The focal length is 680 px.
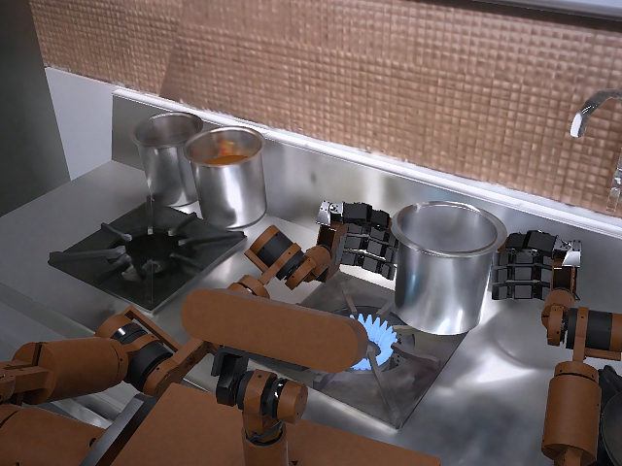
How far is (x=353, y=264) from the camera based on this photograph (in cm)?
151.1

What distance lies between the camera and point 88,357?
0.940 meters

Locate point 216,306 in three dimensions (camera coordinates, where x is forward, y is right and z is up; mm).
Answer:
(567, -79, -61)

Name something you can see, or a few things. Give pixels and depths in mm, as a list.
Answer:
- burner grate (205,240): 1796 mm
- wall tap spout (612,92): 1243 mm
- steel pot (447,286): 1331 mm

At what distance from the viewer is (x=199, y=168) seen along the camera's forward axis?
1.724 metres

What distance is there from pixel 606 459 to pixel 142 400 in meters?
0.887

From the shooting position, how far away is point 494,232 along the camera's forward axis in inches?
53.30

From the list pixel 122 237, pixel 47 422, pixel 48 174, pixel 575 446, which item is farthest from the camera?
pixel 48 174

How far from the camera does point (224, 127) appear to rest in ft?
6.052

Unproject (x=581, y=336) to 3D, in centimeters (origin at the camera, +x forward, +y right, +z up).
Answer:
(102.8, 40.9, -15.7)

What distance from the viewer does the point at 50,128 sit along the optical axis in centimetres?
251.0

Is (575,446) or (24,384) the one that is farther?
(575,446)

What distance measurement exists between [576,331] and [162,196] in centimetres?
123.3

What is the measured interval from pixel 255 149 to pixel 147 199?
363 millimetres

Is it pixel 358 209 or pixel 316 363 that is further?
pixel 358 209

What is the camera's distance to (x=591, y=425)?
0.941 metres

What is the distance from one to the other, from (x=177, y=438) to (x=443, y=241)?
919mm

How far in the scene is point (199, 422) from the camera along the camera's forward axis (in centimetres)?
69.1
